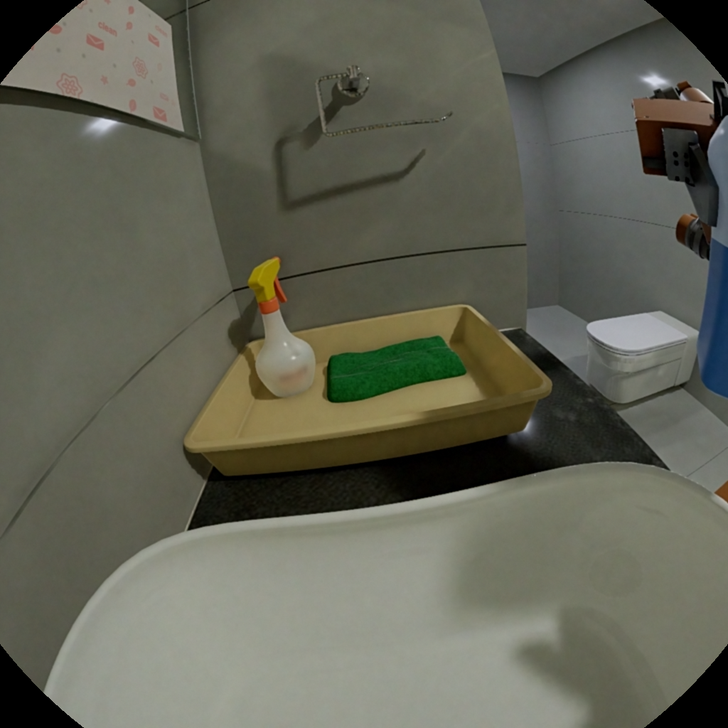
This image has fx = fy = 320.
Distance between the white toilet @ (x=667, y=365) and the white spray bottle @ (x=291, y=357) please
A. 100.0 centimeters B. 54.5 centimeters C. 183.4 centimeters
Answer:
C
Check whether the distance from the camera to the spot at (x=355, y=598) is below 30 centimeters.
A. No B. Yes
Answer:
B
What's the distance from my viewpoint to the white toilet @ (x=667, y=365)?
A. 68.5 centimeters B. 183.7 centimeters C. 41.8 centimeters D. 112.2 centimeters
Answer:
D
How far back from the lens is the white spray bottle @ (x=291, y=357)?
A. 21.5 centimeters B. 45.3 centimeters C. 31.2 centimeters D. 65.8 centimeters
Answer:
B
Distance of the chrome wall-mounted holder @ (x=352, y=80) from the lens?
A. 33.1 centimeters B. 61.2 centimeters C. 17.9 centimeters D. 113.3 centimeters
Answer:
A
Can you measure the spot at (x=355, y=598) to the chrome wall-mounted holder @ (x=352, y=80)?
A. 602.5 centimeters B. 57.5 centimeters C. 125.8 centimeters D. 275.3 centimeters
Answer:
B
what depth is the spot at (x=429, y=608) at
A. 6.7 centimeters B. 60.2 centimeters C. 29.0 centimeters D. 14.0 centimeters
Answer:
D
Report the depth value at the spot at (x=507, y=471).
A. 50.7 centimeters B. 90.9 centimeters C. 28.2 centimeters
Answer:
C
